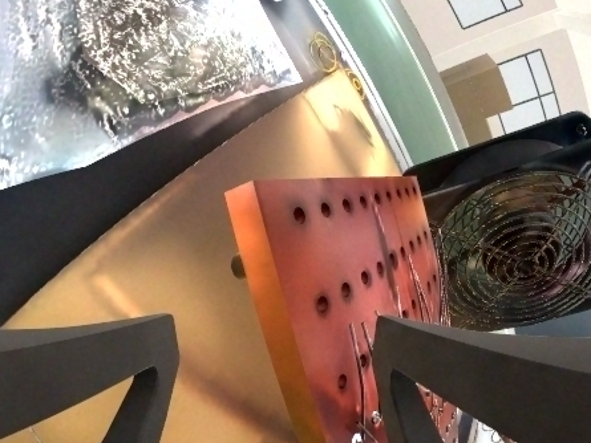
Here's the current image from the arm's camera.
How much lateral travel brings the tool tip in line with the clear plastic bag at (170, 5)?
1) 47 millimeters right
2) 47 millimeters left

2

How much lateral travel brings the tool tip in line with the point at (355, 169)?
1) 55 millimeters right
2) 55 millimeters left

1

How much lateral travel brings the tool tip in line with the point at (311, 268) in millimeters?

11 millimeters right.

In the wrist cam, what up/down offset separates the end effector's pointing axis from the clear plastic bag at (170, 5)?
1) 111 millimeters down
2) 111 millimeters up

2

What distance is the clear plastic bag at (170, 5) from the camera at?
1) 46 millimeters
2) 116 millimeters
3) 184 millimeters
4) 73 millimeters

2

